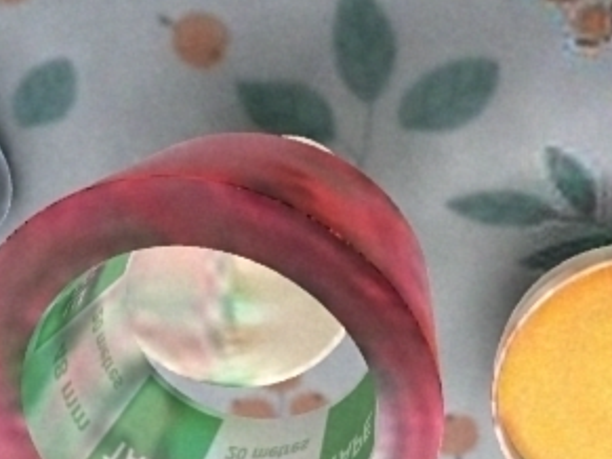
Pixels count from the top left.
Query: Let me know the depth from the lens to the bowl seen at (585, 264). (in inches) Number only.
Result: 7.3
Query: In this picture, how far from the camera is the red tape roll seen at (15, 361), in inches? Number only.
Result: 5.4
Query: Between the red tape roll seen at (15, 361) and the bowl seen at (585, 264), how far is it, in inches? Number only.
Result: 6.6
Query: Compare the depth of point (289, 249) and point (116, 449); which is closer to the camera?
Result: point (289, 249)
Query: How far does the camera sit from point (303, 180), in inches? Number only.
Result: 5.1
